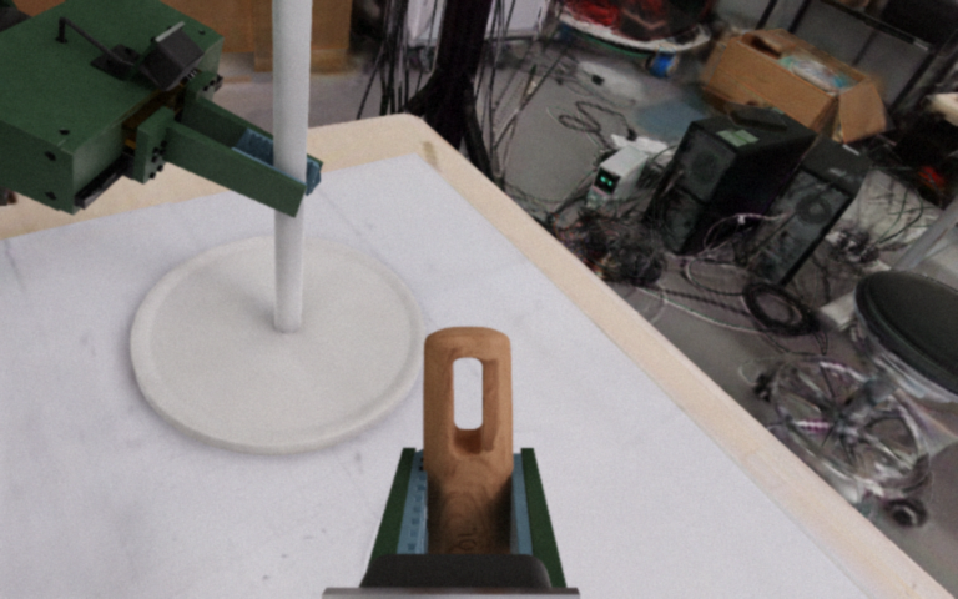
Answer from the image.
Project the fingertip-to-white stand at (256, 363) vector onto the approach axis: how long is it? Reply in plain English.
To be level with the white stand at (256, 363), the gripper must still advance 24.4 centimeters.
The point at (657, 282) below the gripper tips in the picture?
No.
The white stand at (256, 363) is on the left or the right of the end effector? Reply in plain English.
Relative to my fingers, the white stand at (256, 363) is on my left.
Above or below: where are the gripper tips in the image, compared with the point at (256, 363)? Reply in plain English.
The gripper tips appear below the point at (256, 363) in the image.
